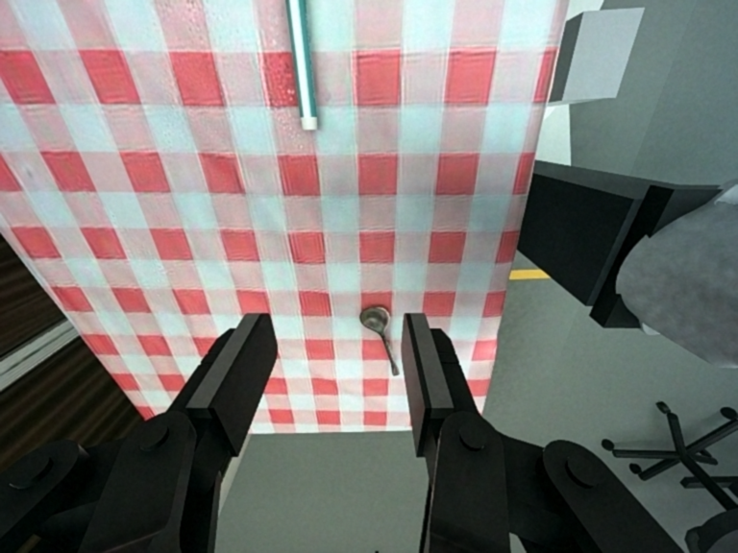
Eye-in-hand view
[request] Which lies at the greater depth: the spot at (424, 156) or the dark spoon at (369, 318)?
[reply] dark spoon at (369, 318)
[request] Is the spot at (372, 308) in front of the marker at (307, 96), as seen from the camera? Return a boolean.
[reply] false
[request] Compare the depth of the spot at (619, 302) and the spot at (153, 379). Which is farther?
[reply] spot at (153, 379)
